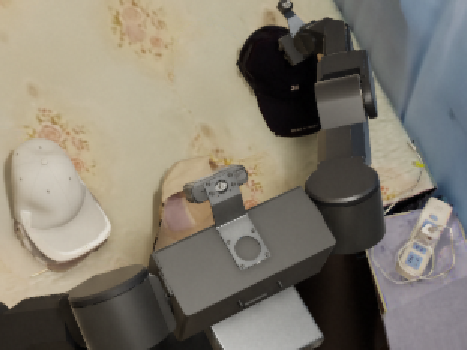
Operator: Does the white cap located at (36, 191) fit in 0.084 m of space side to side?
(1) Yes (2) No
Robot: 2
